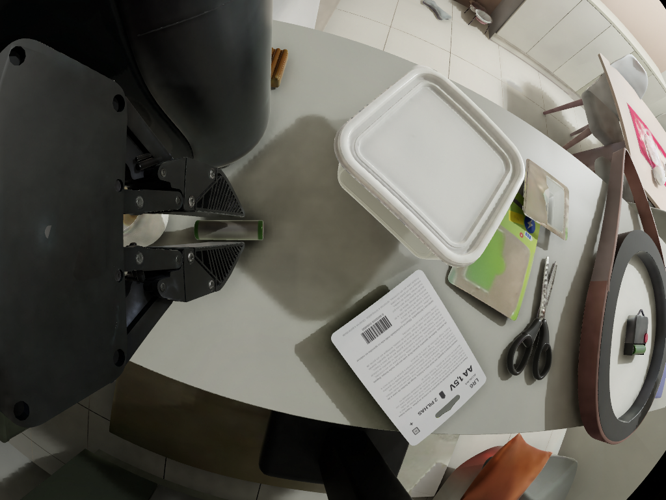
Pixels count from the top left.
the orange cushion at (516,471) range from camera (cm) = 86.3
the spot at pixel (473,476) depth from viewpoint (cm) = 107.1
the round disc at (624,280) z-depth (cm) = 27.2
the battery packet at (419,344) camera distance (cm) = 20.6
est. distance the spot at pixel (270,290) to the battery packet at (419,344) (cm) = 11.5
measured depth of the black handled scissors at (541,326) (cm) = 24.1
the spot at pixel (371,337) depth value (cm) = 20.0
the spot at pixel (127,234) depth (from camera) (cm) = 15.7
